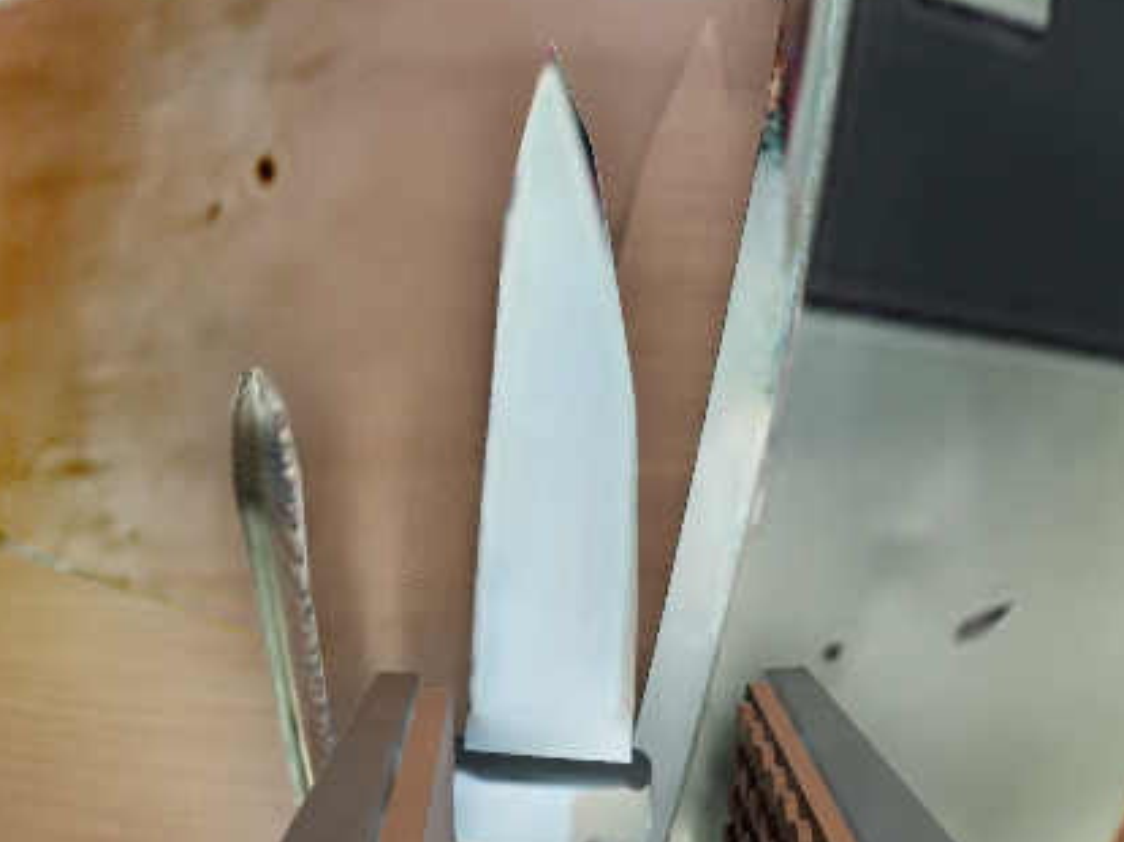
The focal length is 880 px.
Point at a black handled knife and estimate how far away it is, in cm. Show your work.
Position in the image: (582, 813)
Edge pixels: (472, 648), (635, 653)
Span in the image = sqrt((635 - 472)^2 + (653 - 648)^2) = 163 px
Actual span ≈ 1.6 cm
Depth = focal length * actual span / span in the image = 880 * 1.6 / 163 = 8.6 cm
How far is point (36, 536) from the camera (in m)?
0.090
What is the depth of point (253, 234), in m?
0.084
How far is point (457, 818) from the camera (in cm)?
8.2
